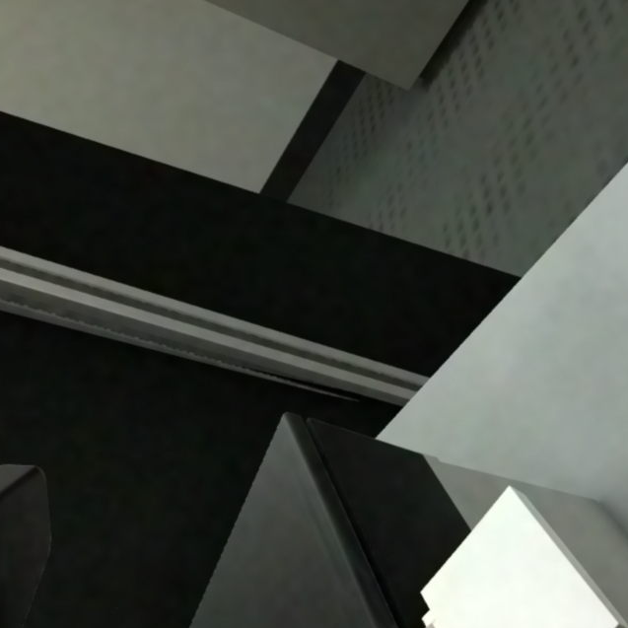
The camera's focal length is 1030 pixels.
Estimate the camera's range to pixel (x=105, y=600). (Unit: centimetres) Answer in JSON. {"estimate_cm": 51.0}
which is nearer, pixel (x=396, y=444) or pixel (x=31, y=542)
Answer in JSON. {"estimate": "pixel (x=31, y=542)"}
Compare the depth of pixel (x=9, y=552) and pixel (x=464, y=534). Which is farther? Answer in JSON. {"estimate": "pixel (x=464, y=534)"}
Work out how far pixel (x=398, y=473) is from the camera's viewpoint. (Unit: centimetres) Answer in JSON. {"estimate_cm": 29.5}
